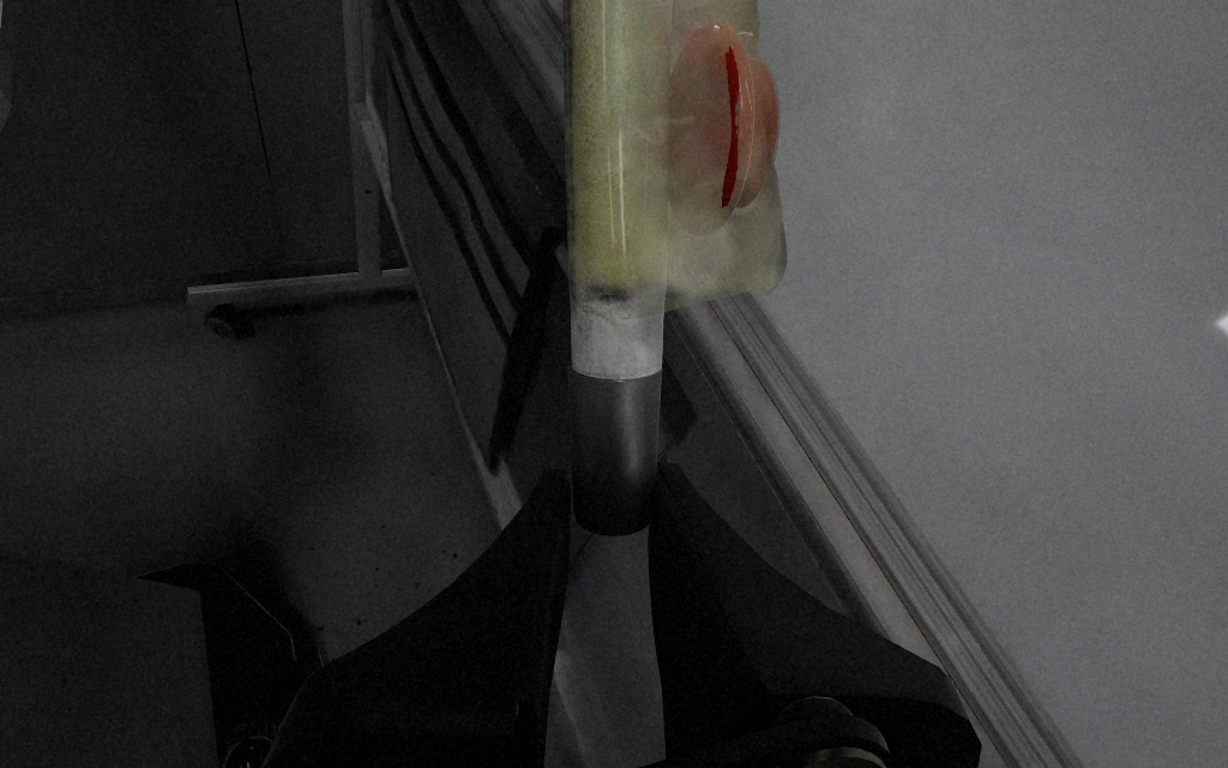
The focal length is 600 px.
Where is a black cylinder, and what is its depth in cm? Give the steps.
Position in the image: (618, 431)
Edge pixels: (570, 448), (657, 453)
Span in the image = √((657 - 570)² + (453 - 448)²) = 87 px
Physical span ≈ 1.5 cm
Distance = focal length · physical span / span in the image = 600 · 1.5 / 87 = 10.3 cm
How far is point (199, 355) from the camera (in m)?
1.021
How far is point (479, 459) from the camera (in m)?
0.565
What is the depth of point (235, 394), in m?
0.998
